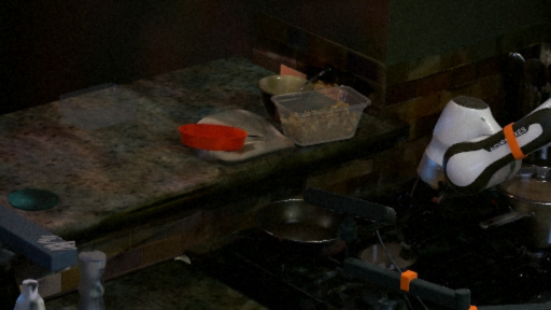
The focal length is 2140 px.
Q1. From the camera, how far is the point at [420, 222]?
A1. 4.15 meters

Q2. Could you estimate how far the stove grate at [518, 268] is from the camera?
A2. 4.29 meters

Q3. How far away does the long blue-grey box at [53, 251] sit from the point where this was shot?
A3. 3.90 meters

